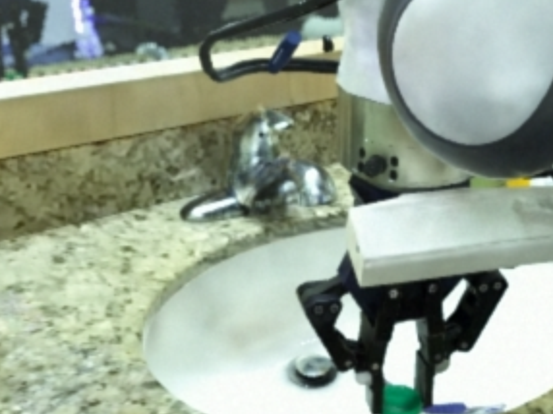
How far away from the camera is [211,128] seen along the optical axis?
0.923 meters

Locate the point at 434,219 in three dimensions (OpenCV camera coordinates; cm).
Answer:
(7.9, 0.6, 42.5)

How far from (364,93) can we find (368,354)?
178 mm

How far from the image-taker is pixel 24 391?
63.6 cm

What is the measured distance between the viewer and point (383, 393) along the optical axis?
558 millimetres

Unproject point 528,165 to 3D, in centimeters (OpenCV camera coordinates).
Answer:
(10.0, -1.7, 33.2)

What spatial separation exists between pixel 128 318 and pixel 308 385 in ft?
0.784

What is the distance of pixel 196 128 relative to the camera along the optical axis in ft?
2.999

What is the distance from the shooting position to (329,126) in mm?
1001

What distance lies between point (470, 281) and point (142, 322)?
298 mm

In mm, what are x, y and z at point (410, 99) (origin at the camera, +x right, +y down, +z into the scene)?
(53, -42, 336)

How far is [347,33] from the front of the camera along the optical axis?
18.07 inches

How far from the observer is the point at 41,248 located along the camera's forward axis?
83.7cm

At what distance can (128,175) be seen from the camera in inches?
35.20

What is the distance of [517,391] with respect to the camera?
78.8cm
